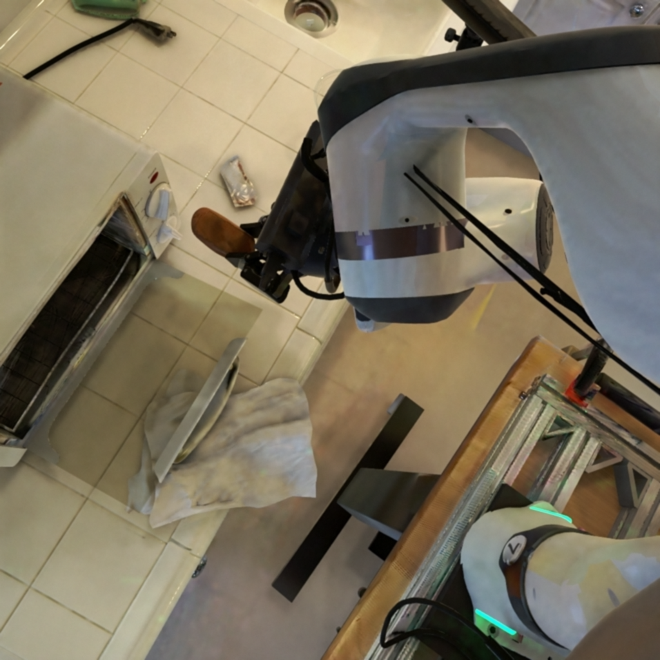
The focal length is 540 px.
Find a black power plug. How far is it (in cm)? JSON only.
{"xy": [164, 30], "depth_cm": 81.2}
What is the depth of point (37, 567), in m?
0.63
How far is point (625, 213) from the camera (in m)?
0.18
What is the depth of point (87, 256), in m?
0.69
